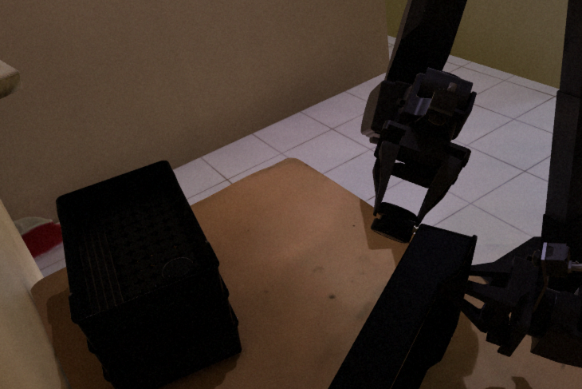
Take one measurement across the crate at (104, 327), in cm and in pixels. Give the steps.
True size ≈ 19.6 cm
Opposite edges: (67, 277), (198, 223)
Apparent size = sqrt((198 - 67)^2 + (277 - 223)^2) = 142 px
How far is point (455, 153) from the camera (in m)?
0.662
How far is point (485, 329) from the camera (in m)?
0.663
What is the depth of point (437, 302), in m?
0.726
